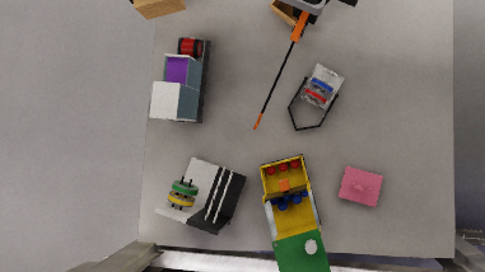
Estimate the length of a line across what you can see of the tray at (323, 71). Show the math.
Physical span ≈ 13.4 cm
Opposite edges: (295, 130), (331, 71)
Span in the image = sqrt((331 - 295)^2 + (130 - 71)^2) = 69 px
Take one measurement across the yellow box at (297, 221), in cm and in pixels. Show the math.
Physical span ≈ 8.9 cm
Opposite edges: (270, 229), (319, 216)
Span in the image = sqrt((319 - 270)^2 + (229 - 216)^2) = 51 px
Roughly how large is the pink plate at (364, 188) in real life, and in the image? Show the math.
Physical span ≈ 7.1 cm
Opposite edges: (342, 181), (379, 191)
Span in the image = sqrt((379 - 342)^2 + (191 - 181)^2) = 38 px
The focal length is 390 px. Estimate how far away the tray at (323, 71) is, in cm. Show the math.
Distance from the camera = focal length * physical span / span in the image = 390 * 13.4 / 69 = 75.7 cm
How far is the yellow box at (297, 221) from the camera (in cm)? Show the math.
Distance from the camera = focal length * physical span / span in the image = 390 * 8.9 / 51 = 68.1 cm
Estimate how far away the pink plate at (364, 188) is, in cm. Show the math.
Distance from the camera = focal length * physical span / span in the image = 390 * 7.1 / 38 = 72.9 cm
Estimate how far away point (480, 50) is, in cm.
157.9
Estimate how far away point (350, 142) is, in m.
0.76
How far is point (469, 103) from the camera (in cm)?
155.6
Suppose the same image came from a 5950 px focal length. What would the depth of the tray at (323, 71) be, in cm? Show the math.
Distance from the camera = focal length * physical span / span in the image = 5950 * 13.4 / 69 = 1155.5 cm
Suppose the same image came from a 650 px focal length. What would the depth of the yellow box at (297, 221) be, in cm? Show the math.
Distance from the camera = focal length * physical span / span in the image = 650 * 8.9 / 51 = 113.4 cm
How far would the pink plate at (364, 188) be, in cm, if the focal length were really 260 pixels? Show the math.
Distance from the camera = focal length * physical span / span in the image = 260 * 7.1 / 38 = 48.6 cm
